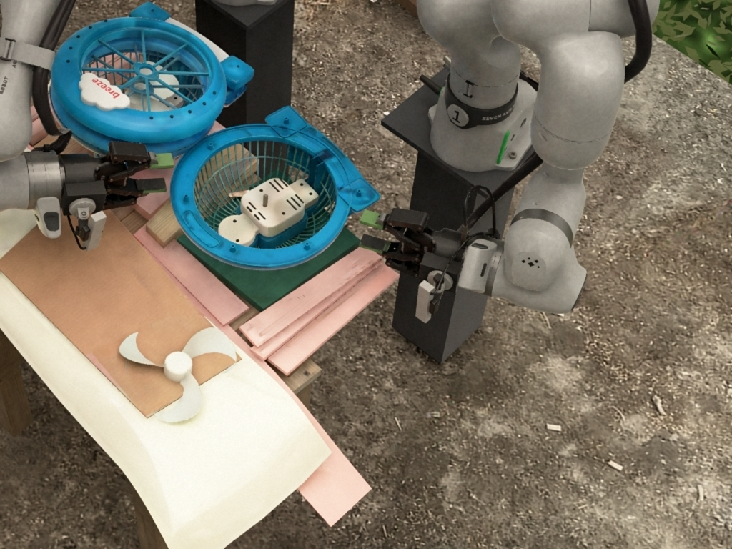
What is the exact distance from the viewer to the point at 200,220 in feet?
7.276

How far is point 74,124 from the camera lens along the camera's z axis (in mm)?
2254

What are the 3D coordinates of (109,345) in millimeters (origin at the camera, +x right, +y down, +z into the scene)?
(-391, 108, 2162)

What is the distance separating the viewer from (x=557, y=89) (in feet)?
6.026

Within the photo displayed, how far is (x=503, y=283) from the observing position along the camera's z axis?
84.58 inches

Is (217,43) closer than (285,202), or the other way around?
(285,202)

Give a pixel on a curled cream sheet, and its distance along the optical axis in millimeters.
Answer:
[259,442], 2133 millimeters

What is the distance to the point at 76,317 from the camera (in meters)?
2.183

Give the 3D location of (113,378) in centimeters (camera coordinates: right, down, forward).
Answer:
(-37.8, 15.6, 212.8)

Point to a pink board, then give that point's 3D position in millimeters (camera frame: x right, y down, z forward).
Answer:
[197, 275], at (-272, 2, 2296)

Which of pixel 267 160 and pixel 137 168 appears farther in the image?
pixel 267 160

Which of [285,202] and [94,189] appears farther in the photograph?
[285,202]

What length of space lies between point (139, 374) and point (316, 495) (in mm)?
325

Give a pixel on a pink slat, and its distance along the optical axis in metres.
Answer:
[285,333], 2.260 metres

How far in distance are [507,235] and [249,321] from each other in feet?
1.455

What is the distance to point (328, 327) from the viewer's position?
228.4cm

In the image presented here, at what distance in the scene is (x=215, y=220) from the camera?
2.338 metres

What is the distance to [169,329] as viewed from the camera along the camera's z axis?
2.198m

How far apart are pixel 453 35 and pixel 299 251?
0.406 meters

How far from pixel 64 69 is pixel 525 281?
0.806 meters
